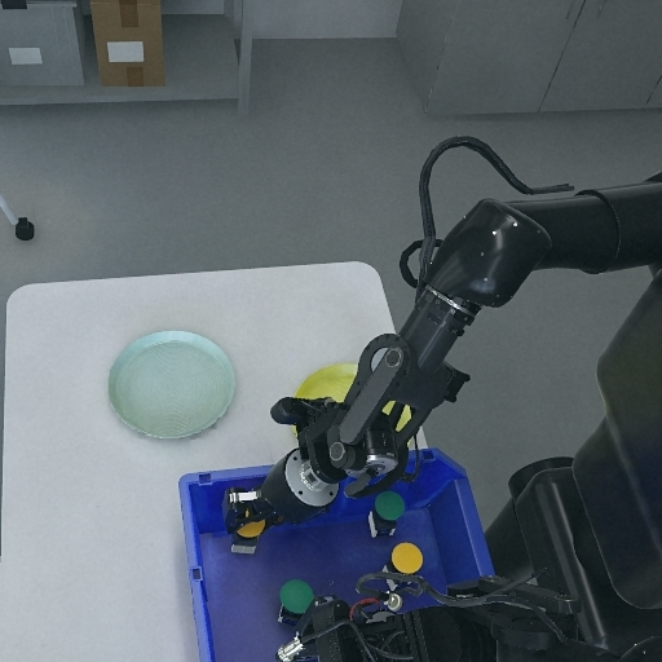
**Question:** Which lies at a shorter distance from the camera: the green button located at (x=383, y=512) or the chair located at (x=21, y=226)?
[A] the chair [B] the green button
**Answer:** [B] the green button

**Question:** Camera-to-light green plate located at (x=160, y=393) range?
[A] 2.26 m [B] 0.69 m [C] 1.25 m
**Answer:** [C] 1.25 m

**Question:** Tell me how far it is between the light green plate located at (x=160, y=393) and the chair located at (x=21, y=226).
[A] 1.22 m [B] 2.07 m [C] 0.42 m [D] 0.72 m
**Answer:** [A] 1.22 m

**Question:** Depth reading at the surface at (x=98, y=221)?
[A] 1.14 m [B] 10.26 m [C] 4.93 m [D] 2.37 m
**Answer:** [D] 2.37 m

